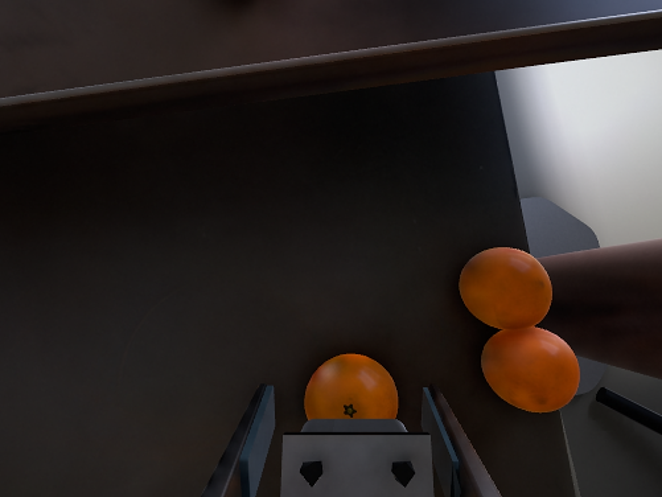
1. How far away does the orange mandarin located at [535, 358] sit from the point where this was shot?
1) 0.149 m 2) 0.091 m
1)
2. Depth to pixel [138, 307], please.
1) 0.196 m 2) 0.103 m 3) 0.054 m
1)
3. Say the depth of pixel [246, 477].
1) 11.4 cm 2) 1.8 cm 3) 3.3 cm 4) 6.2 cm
1)
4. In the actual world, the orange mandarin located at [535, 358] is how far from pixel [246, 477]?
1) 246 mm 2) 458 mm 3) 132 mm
3)
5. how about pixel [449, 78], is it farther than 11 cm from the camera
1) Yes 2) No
1)
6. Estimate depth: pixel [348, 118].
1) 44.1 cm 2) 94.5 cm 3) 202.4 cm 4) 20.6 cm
4)
